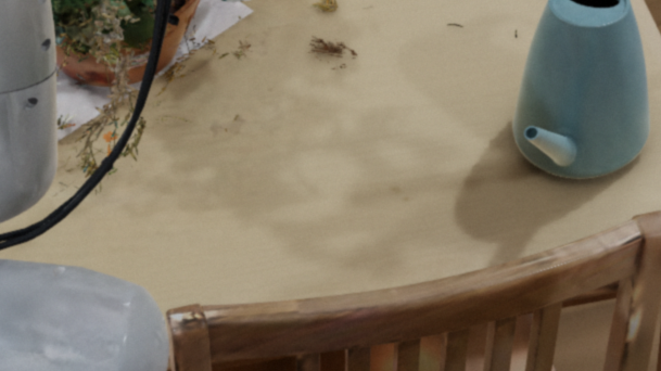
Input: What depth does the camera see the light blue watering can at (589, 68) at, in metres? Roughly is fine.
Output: 2.1
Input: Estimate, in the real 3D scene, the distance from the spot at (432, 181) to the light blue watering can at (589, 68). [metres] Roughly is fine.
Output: 0.2
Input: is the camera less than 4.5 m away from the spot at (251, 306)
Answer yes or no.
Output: yes
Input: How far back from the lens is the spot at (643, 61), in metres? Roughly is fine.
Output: 2.2
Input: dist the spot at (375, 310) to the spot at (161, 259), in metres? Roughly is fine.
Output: 0.3
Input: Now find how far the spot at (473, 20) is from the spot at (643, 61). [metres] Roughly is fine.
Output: 0.3
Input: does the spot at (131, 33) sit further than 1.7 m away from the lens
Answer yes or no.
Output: yes
